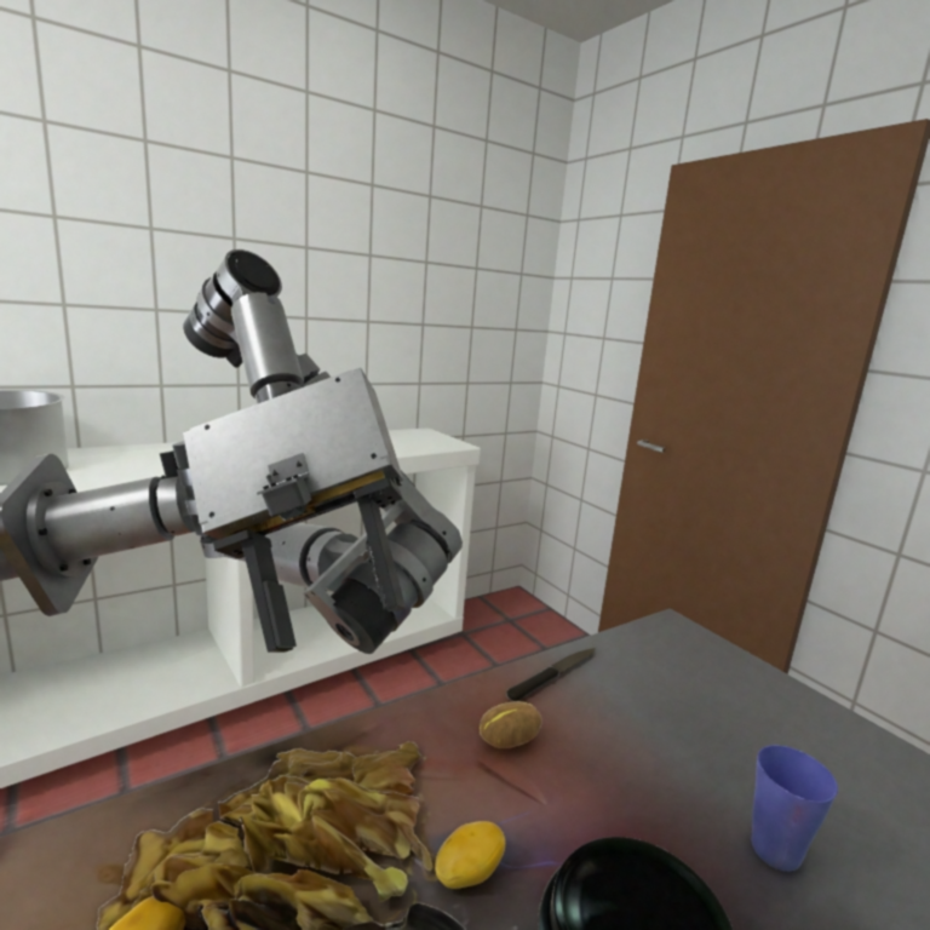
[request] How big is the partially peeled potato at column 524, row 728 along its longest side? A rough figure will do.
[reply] 9 centimetres or so.
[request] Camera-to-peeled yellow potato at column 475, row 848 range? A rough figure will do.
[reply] Roughly 60 centimetres.
